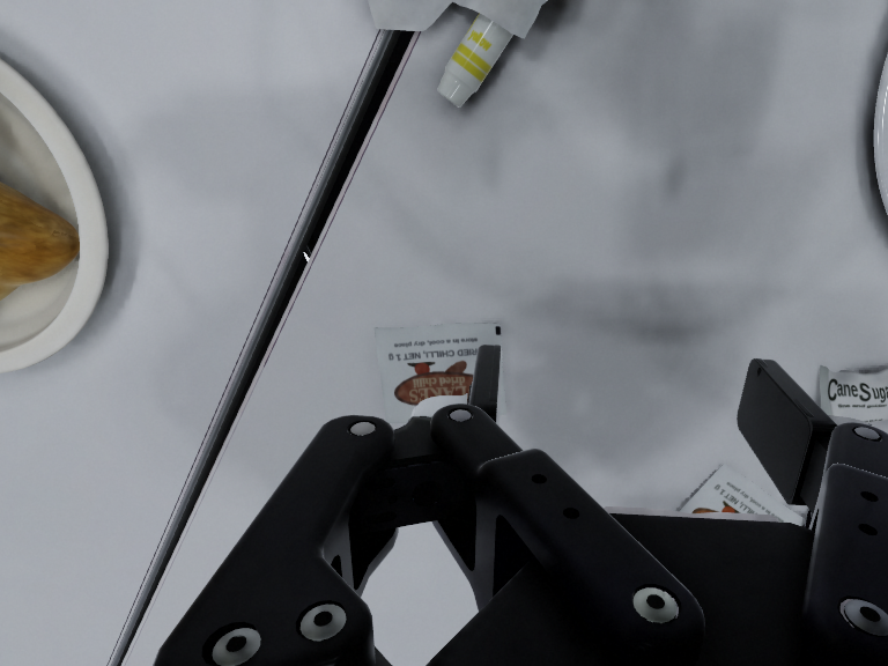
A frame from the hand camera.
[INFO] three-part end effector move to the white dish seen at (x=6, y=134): 0.25 m to the left, 0.06 m up, 0.10 m forward
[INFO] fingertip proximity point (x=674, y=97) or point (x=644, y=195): point (x=644, y=195)
